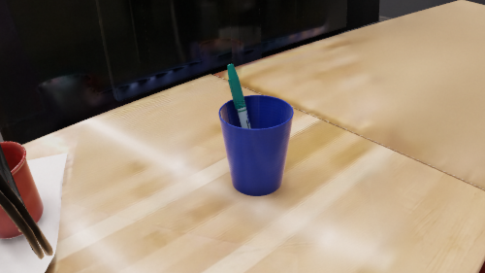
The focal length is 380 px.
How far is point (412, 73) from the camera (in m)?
0.75
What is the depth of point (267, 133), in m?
0.38
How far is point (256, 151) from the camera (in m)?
0.39
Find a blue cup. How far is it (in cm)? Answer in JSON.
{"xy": [263, 145], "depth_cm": 38.5}
